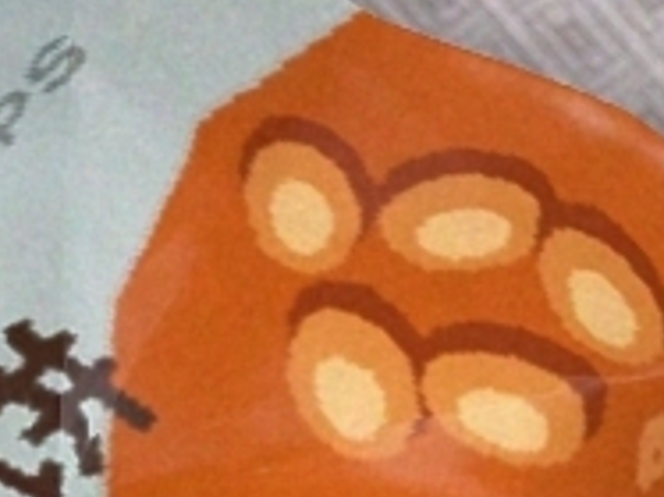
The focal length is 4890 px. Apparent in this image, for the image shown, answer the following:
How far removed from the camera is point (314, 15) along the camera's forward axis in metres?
0.43

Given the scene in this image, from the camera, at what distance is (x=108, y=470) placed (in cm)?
40.3

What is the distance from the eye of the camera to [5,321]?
408mm

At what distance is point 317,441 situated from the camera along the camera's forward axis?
15.98 inches

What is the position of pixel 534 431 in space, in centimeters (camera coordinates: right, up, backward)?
(1.7, -1.5, -41.1)

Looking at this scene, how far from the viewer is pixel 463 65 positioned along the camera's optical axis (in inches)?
17.18

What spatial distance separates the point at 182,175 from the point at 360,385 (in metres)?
0.02

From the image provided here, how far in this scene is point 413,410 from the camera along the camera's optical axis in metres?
0.41

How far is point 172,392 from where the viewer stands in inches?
15.98

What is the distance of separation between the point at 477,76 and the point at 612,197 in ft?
0.06

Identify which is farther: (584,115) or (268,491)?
(584,115)

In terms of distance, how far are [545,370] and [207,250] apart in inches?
1.19

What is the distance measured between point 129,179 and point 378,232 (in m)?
0.02

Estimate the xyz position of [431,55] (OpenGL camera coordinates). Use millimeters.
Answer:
(9, 17, -436)

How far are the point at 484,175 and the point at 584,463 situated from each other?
0.095 feet

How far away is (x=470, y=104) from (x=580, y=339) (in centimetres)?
2.7

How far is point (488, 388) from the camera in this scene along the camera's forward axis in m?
0.41

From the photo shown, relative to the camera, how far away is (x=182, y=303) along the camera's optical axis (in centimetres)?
41.0

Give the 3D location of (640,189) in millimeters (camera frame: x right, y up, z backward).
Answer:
(27, 5, -430)
